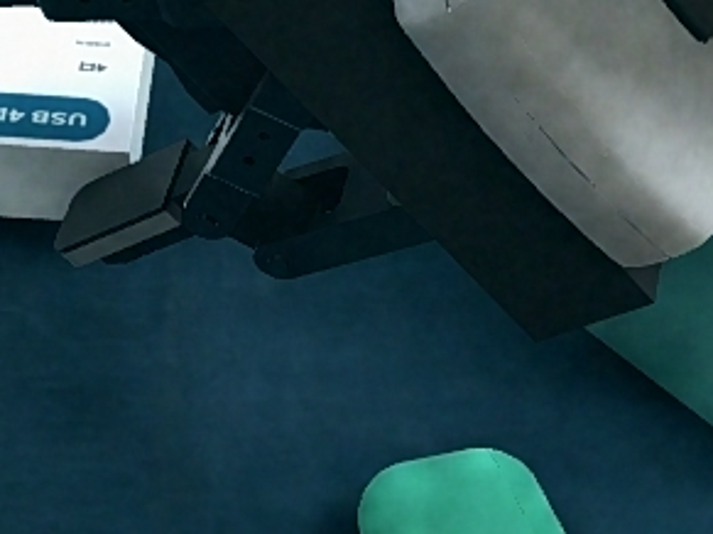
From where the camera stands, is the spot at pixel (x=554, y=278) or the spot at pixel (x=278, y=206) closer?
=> the spot at pixel (x=554, y=278)
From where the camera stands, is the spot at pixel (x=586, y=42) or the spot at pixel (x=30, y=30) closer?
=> the spot at pixel (x=586, y=42)
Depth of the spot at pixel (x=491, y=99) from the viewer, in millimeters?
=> 303 mm
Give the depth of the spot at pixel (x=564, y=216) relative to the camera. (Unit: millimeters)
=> 334 mm
